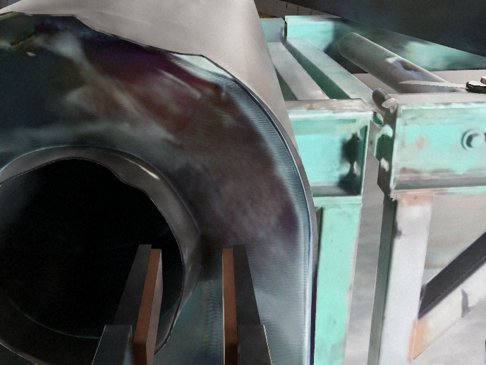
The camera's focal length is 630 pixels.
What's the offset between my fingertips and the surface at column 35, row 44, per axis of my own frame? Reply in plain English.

The displacement from the fingertips to the surface at column 35, row 44 in the end-effector frame is 0.043 m left, 0.065 m up and 0.013 m forward.

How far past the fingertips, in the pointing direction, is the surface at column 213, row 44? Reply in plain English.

The fingertips would draw even with the surface at column 213, row 44 after a forward move of 0.024 m.

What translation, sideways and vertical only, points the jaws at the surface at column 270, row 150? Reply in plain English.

To aim the arm at the surface at column 270, row 150, jog it 0.024 m right and 0.034 m up.

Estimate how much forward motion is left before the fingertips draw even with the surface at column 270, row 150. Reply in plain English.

The axial distance from the jaws to the surface at column 270, row 150 is 0.013 m.

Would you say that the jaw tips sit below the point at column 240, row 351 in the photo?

No.

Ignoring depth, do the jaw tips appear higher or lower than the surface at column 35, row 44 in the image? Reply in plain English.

In the image, the jaw tips appear lower than the surface at column 35, row 44.

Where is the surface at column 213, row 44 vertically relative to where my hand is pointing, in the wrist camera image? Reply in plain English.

In the gripper's frame, the surface at column 213, row 44's up/down displacement from the approach line is 0.063 m up.

